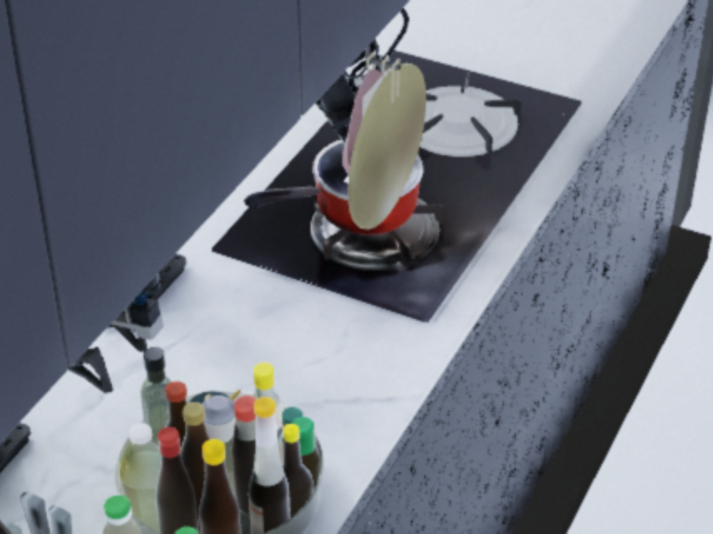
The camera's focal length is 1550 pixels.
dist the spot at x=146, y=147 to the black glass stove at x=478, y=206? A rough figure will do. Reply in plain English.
About 149 centimetres.

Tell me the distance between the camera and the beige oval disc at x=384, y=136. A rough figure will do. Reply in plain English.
It's about 201 centimetres away.

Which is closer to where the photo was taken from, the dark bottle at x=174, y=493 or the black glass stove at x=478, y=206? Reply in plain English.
Should be the dark bottle.

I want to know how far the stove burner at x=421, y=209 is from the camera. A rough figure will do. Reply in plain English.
Roughly 280 centimetres from the viewpoint.

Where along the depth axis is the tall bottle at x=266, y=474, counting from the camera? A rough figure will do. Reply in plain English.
212 centimetres, roughly.

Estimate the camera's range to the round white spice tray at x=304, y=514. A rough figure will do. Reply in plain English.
I'd say 222 centimetres.

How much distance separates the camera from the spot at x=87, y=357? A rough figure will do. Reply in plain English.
Somewhere near 204 centimetres.

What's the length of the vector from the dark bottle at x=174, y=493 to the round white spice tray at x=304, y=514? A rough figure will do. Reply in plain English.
Straight line: 21 centimetres.

